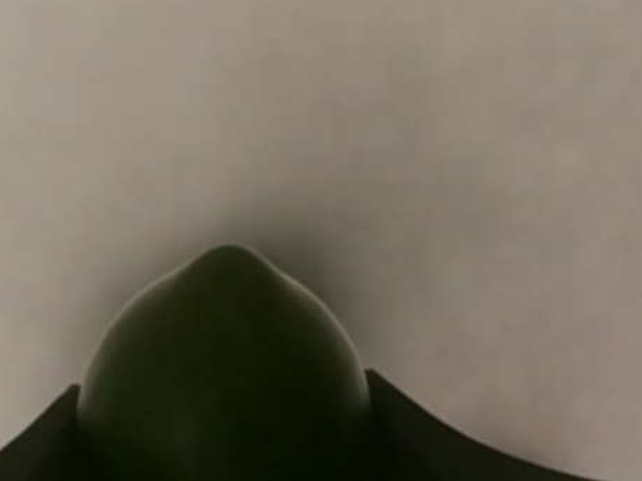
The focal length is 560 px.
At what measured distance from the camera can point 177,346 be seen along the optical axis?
8.1 centimetres

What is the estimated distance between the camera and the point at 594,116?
141 mm

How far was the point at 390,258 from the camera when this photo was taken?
0.141 meters

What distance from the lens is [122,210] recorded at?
0.406 feet

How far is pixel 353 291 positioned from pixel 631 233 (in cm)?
8.9

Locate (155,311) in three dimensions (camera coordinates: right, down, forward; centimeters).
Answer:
(-2.6, 1.2, 8.7)

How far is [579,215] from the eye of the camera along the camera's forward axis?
149 millimetres

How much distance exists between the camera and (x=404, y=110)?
0.130 m

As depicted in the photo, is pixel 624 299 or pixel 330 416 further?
pixel 624 299

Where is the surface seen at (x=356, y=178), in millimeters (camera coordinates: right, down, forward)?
(8, -14, 133)

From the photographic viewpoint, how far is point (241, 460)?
76mm

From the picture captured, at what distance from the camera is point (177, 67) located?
11.6 cm

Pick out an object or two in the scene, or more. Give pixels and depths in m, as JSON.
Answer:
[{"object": "dark green fruit", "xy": [210, 446], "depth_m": 0.076}]

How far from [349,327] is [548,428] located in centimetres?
8.5

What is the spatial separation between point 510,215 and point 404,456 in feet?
0.261

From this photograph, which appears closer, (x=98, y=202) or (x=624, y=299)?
(x=98, y=202)

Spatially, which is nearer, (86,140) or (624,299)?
(86,140)

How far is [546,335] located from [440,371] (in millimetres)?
35
